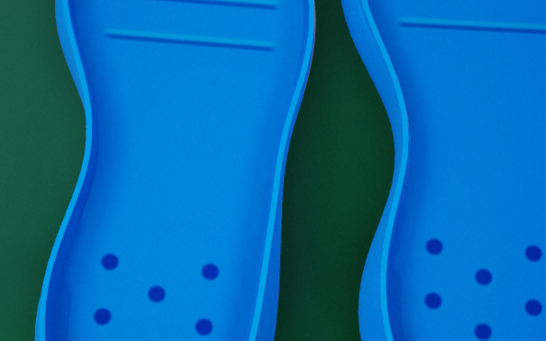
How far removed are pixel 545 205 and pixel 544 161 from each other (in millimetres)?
17

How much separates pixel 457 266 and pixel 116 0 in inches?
5.96

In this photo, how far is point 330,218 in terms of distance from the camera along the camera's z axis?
0.563 m

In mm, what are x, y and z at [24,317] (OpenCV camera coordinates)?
(-82, 49, 546)

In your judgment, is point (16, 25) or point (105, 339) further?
point (16, 25)

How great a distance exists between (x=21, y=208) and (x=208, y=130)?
0.069m

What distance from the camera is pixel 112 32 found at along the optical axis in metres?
0.569

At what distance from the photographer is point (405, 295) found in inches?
20.80

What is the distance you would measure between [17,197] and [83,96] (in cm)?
4.3

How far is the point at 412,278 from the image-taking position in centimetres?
53.0

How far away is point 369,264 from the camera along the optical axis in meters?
0.538

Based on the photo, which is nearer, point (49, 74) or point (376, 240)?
point (376, 240)

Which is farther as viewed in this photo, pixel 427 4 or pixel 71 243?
pixel 427 4

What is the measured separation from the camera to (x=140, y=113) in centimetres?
55.4

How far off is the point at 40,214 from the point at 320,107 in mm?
104

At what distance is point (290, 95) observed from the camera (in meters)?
0.555

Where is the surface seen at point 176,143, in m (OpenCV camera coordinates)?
(-0.032, -0.009, 0.549)

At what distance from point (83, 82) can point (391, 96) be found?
0.339ft

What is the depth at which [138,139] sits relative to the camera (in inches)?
21.63

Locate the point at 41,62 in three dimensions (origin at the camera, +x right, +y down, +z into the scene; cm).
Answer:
(-8.1, -3.8, 58.1)

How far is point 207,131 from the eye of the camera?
0.552 metres
